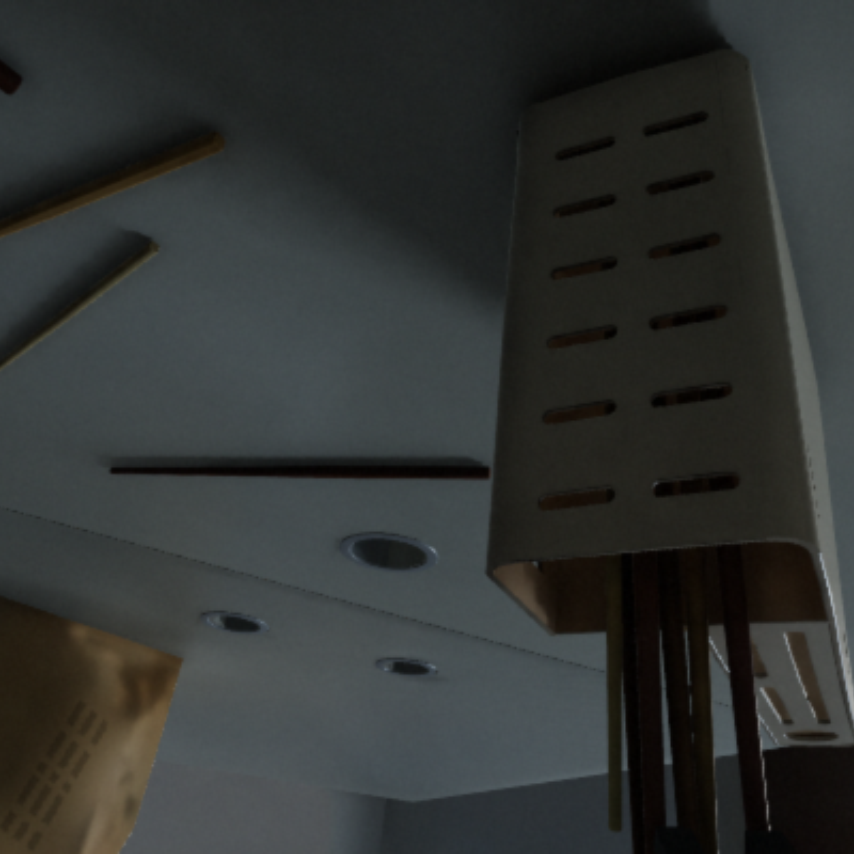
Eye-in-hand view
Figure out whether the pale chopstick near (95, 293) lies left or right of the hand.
left
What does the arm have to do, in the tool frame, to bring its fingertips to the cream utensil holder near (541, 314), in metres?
left by 0.035 metres, then up by 0.127 metres, then forward by 0.042 metres
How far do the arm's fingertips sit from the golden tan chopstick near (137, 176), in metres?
0.294 metres
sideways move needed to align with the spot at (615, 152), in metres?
left by 0.012 metres
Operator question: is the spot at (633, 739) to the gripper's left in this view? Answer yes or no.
yes
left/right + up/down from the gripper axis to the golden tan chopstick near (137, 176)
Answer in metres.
left by 0.183 metres, then up by 0.193 metres
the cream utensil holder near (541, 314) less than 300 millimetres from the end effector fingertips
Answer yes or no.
yes
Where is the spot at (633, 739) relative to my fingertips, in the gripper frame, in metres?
left by 0.013 metres, then up by 0.016 metres, then forward by 0.032 metres
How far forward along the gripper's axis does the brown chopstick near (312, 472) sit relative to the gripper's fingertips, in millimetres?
334 millimetres
